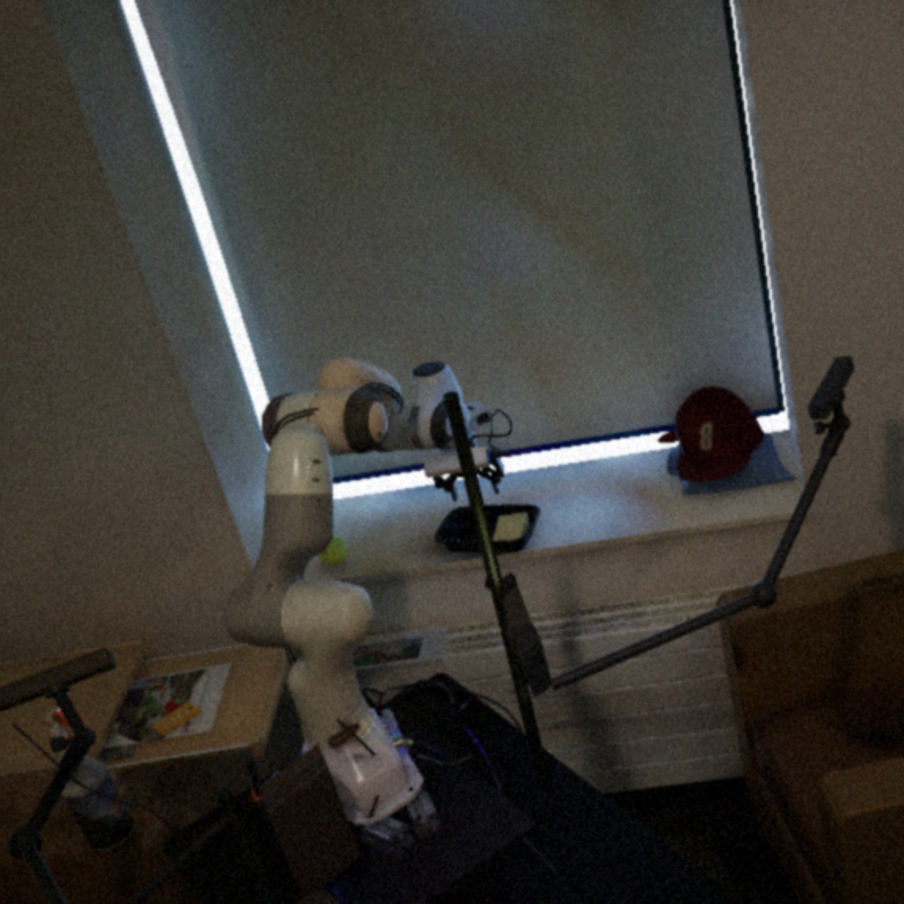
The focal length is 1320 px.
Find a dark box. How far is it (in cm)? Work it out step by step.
Location: (309, 804)
Edges: (276, 834), (343, 807)
Size in the image = √((343 - 276)² + (834 - 807)²) = 72 px
Real size ≈ 10.5 cm
Depth = focal length · real size / size in the image = 1320 · 10.5 / 72 = 192.5 cm
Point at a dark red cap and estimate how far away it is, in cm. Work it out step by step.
Location: (721, 419)
Edges: (676, 414), (746, 463)
Size in the image = √((746 - 676)² + (463 - 414)²) = 85 px
Real size ≈ 19.9 cm
Depth = focal length · real size / size in the image = 1320 · 19.9 / 85 = 309.0 cm
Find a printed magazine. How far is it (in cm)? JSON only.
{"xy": [164, 700], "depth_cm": 275.2}
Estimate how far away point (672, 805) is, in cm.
321.1
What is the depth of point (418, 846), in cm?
216.6
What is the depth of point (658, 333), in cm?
302.4
